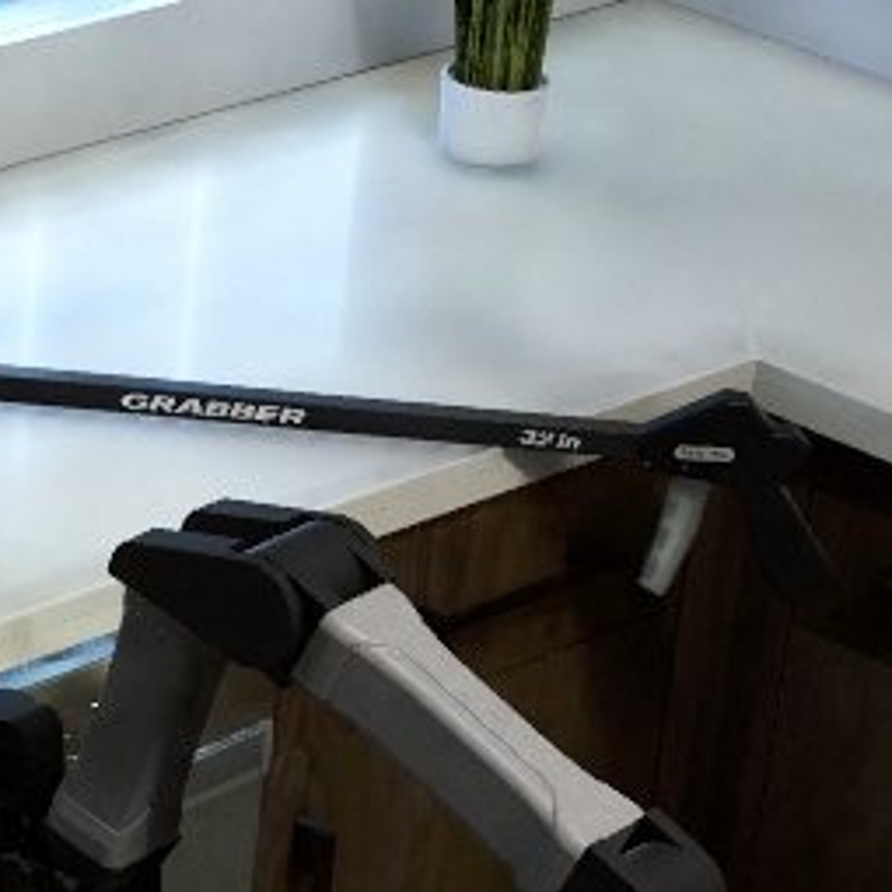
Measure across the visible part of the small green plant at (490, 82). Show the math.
Real size ≈ 9.0 cm
Edges: (441, 80), (548, 85)
Apparent size = √((548 - 441)² + (85 - 80)²) = 107 px
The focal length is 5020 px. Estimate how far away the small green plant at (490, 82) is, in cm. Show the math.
Distance = focal length · real size / apparent size = 5020 · 9.0 / 107 = 422.2 cm
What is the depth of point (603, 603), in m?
3.663
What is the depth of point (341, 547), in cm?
273.4
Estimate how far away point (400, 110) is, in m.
4.098
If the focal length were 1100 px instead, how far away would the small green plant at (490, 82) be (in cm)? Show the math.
Distance = focal length · real size / apparent size = 1100 · 9.0 / 107 = 92.5 cm
